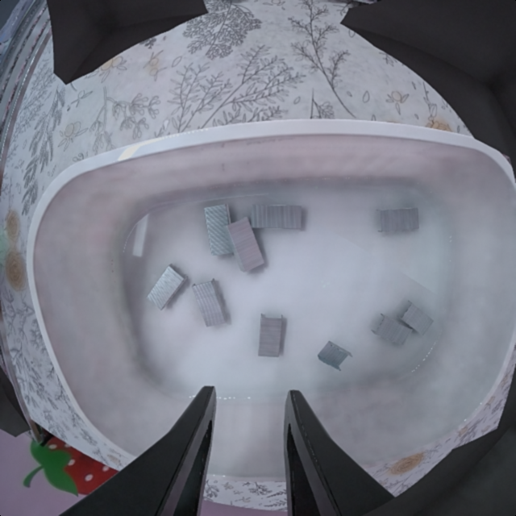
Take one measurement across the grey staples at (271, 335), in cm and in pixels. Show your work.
Real size ≈ 1.2 cm
Opposite edges: (259, 334), (280, 336)
Size in pixels = sqrt((280 - 259)^2 + (336 - 334)^2) = 21 px
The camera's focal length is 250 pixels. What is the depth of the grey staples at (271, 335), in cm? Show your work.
Depth = focal length * real size / size in pixels = 250 * 1.2 / 21 = 14.3 cm
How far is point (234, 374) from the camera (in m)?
0.16
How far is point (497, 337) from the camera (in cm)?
9.2
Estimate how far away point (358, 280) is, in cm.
14.2
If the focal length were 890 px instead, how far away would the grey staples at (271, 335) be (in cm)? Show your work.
Depth = focal length * real size / size in pixels = 890 * 1.2 / 21 = 50.9 cm
